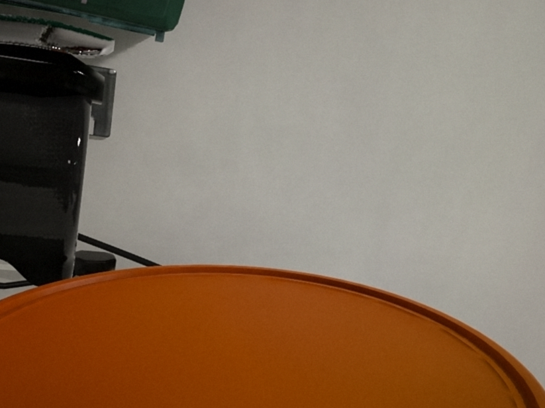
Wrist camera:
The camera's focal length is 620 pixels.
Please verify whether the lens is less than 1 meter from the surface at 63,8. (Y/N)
Y
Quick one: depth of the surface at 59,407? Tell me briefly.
Approximately 0.064 meters.
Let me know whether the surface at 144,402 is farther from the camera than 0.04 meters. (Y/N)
Y
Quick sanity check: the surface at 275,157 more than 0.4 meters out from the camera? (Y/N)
Y
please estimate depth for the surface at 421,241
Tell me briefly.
About 0.888 meters from the camera.
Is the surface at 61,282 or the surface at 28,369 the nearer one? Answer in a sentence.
I'd say the surface at 28,369.
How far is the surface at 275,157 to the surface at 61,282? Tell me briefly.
Straight line: 0.707 meters.
